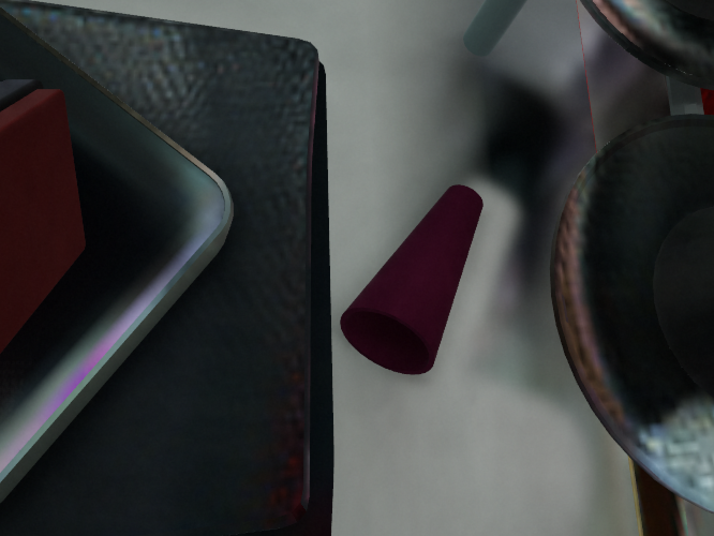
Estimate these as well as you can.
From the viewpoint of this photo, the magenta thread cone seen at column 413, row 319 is 16.1 in away.
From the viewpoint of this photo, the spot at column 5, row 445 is 5.9 in away.
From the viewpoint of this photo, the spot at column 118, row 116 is 6.9 in away.
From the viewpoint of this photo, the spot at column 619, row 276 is 10.2 in away.
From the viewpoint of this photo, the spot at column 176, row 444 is 6.8 in away.
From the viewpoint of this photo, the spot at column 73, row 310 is 6.3 in away.
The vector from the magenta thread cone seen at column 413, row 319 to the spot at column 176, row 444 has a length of 9.7 in.
